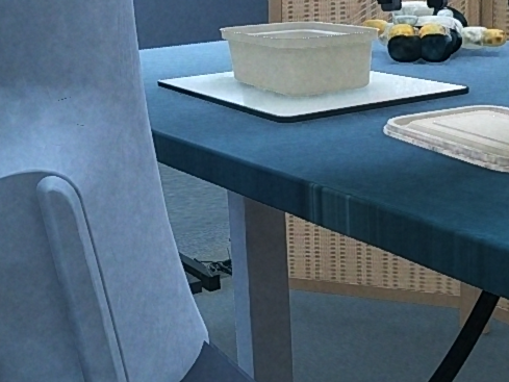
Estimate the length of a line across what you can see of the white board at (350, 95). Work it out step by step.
Physical size ≈ 26.8 cm
Edge pixels: (194, 97), (458, 95)
Apparent size = √((458 - 194)² + (97 - 95)²) = 264 px
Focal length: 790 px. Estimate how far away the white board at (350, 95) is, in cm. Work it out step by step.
Distance from the camera = focal length · physical size / apparent size = 790 · 26.8 / 264 = 80.2 cm
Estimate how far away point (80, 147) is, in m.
0.22
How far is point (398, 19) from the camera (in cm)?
107.4
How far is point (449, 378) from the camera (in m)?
0.62
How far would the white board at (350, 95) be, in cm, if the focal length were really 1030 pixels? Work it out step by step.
Distance from the camera = focal length · physical size / apparent size = 1030 · 26.8 / 264 = 104.6 cm
